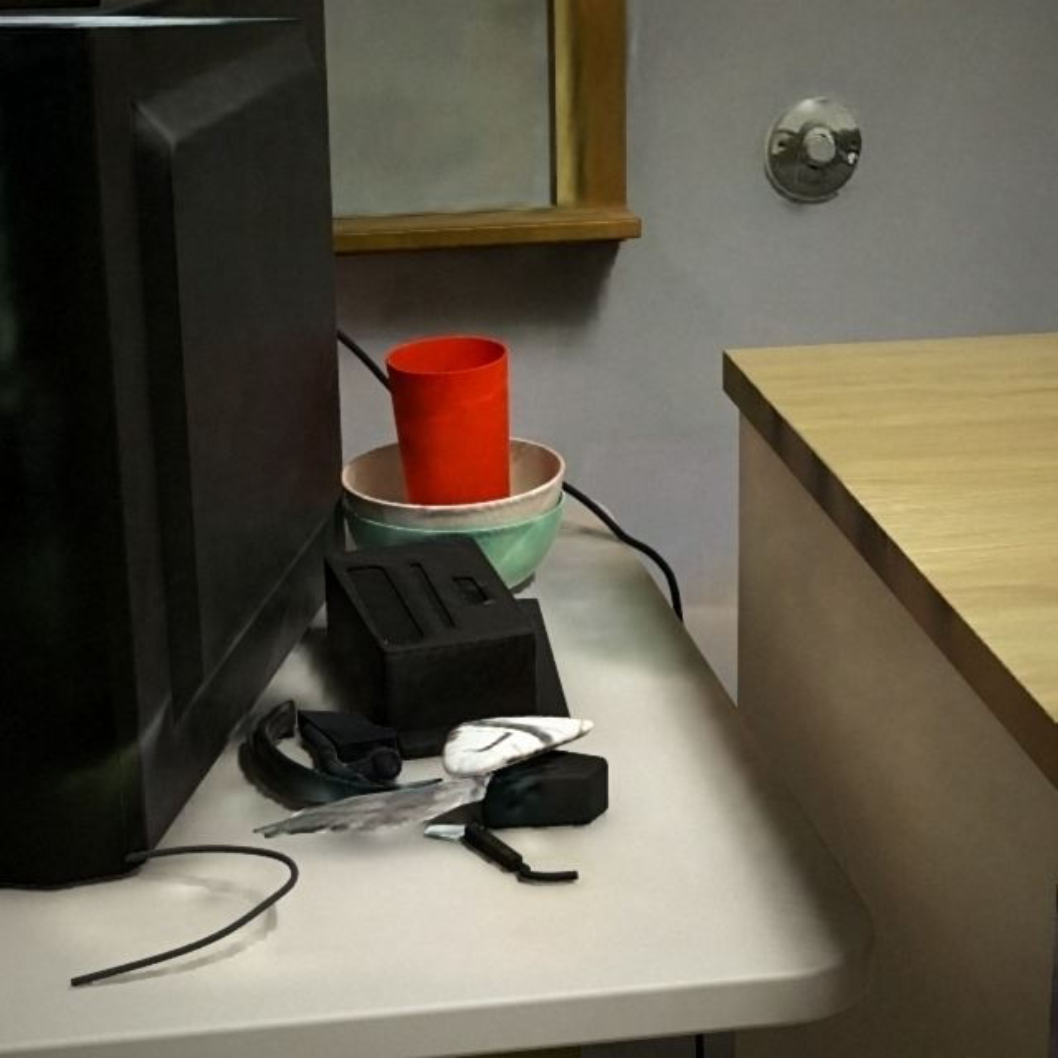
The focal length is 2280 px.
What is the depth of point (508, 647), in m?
1.295
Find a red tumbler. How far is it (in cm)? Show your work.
Pixel: (452, 389)
Opposite edges: (395, 424), (508, 418)
Span in pixels = sqrt((508 - 395)**2 + (424 - 418)**2) = 113 px
Physical span ~ 7.5 cm
Depth = focal length * physical span / span in pixels = 2280 * 7.5 / 113 = 151.3 cm
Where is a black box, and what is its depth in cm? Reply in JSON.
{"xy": [452, 604], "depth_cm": 134.2}
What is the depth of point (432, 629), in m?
1.303
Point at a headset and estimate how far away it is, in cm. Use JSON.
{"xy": [268, 764], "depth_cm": 123.2}
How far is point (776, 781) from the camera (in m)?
1.242
